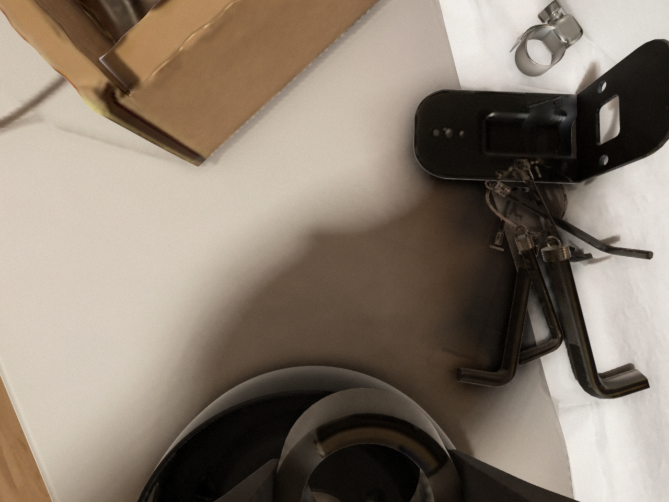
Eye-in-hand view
[request] Would a 3 cm advance of the TCP along its approach vector fall short of the metal hose clamp at (557, 33)?
[reply] yep
[request] move needed by the fingertips to reach the black metal bracket at (480, 146), gripper frame
Give it in centimetres. Roughly is fine.
[reply] right 6 cm, up 12 cm and forward 5 cm
[request] How far does the metal hose clamp at (557, 33) sit to either side of the jaws, in centimetres? Roughly is fine.
[reply] right 9 cm
[request] To aim straight at the metal hose clamp at (557, 33), how far up or down in the tool frame should the gripper travel, in centimetres? Roughly is fine.
[reply] up 17 cm
